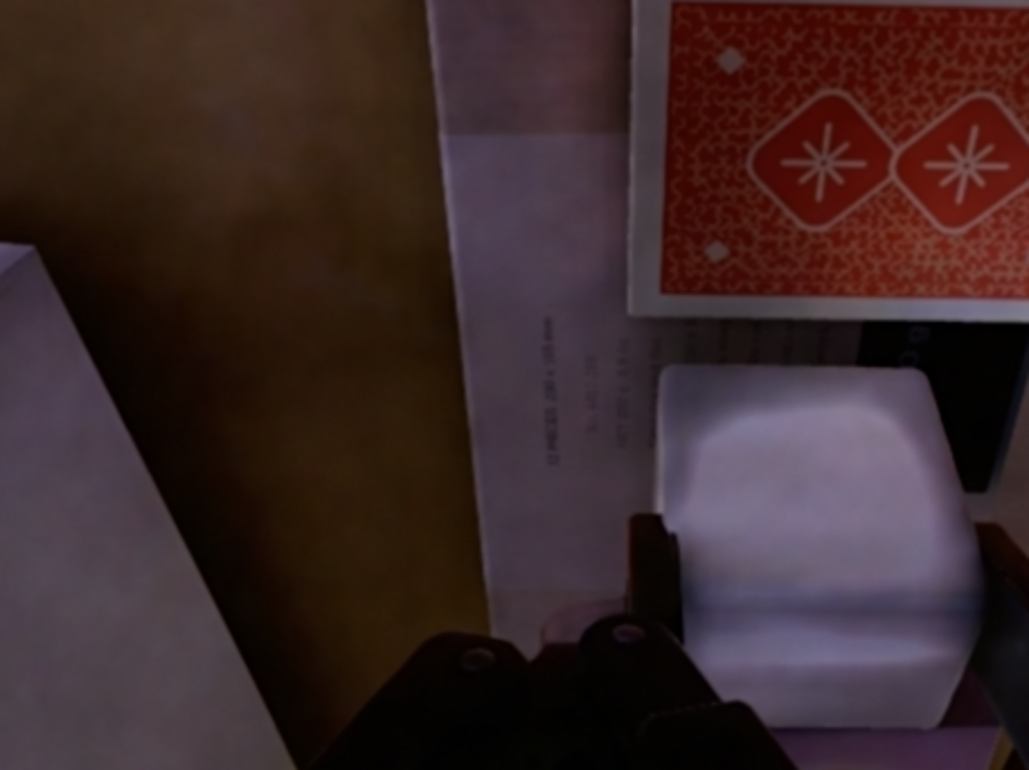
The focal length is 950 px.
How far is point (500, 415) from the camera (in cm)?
21.8
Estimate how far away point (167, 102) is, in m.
0.213
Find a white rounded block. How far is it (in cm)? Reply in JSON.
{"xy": [883, 611], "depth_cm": 14.5}
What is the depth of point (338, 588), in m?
0.278
